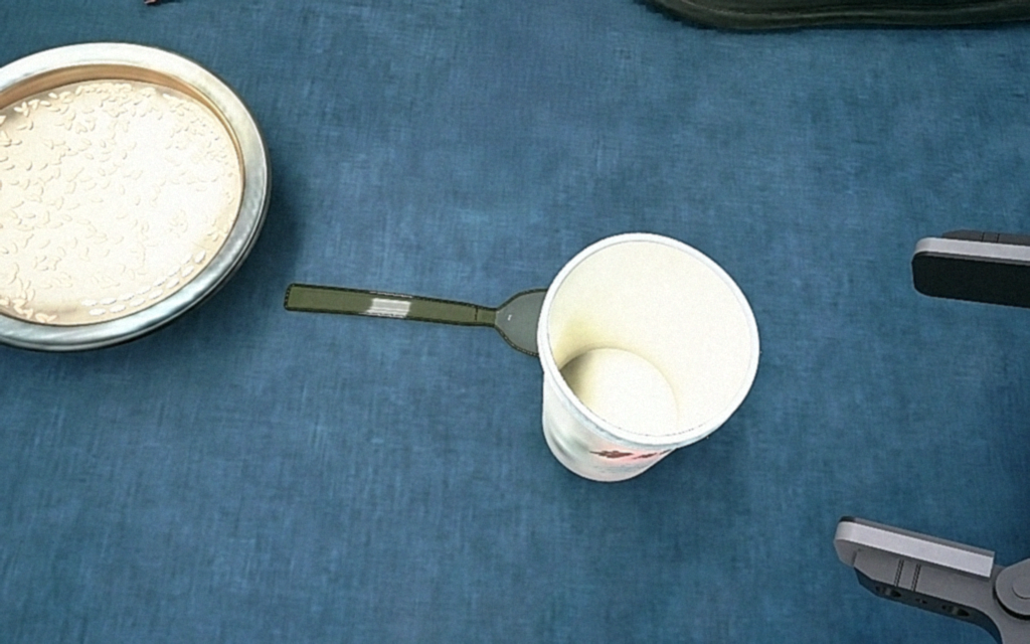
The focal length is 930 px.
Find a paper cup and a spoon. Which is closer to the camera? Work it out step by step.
Paper cup: pixel (666, 304), depth ≈ 33.8 cm
Spoon: pixel (524, 304), depth ≈ 38.9 cm
Comparison: 33.8 < 38.9
Closer: paper cup
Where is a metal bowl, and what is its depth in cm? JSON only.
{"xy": [148, 61], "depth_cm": 37.9}
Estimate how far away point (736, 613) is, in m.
0.35
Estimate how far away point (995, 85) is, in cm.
46.0
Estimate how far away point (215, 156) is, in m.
0.37
